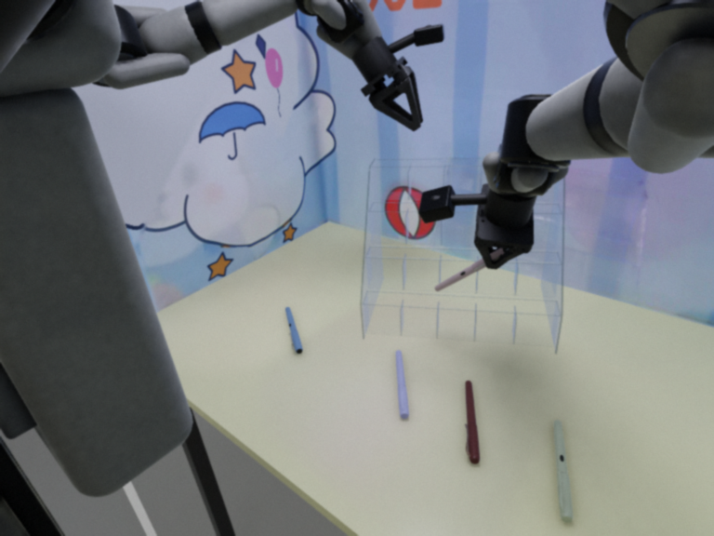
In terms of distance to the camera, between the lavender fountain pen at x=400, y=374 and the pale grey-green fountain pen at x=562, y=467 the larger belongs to the lavender fountain pen.
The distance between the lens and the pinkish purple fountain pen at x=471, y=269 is 682 millimetres.
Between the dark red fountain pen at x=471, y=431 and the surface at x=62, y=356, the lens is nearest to the surface at x=62, y=356.
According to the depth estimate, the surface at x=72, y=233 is 269 millimetres from the camera.
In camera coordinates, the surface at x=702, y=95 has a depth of 148 millimetres.
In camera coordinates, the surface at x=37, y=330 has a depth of 270 millimetres.
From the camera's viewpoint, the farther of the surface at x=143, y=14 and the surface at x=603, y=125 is the surface at x=143, y=14.
